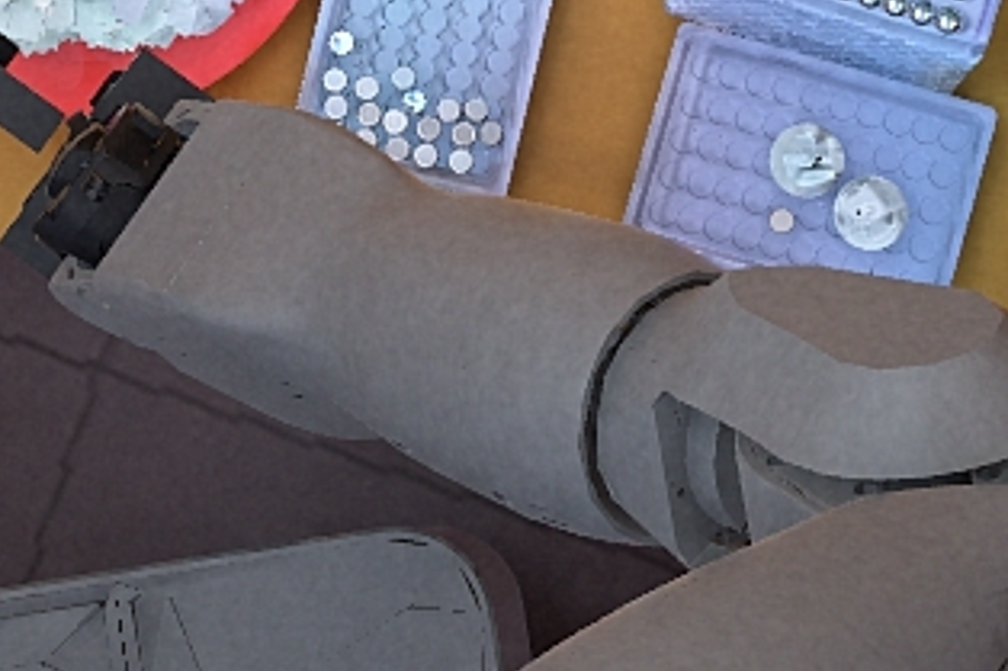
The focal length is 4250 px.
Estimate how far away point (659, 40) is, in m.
1.897
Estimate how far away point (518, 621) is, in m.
2.275
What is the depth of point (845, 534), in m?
1.226
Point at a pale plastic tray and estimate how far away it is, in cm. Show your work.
Position in the image: (938, 158)
Endpoints: (649, 128), (968, 219)
Span in the image = √((968 − 649)² + (219 − 128)²) = 332 px
Real span ≈ 14.5 cm
Distance from the camera = focal length × real span / span in the image = 4250 × 14.5 / 332 = 185.6 cm
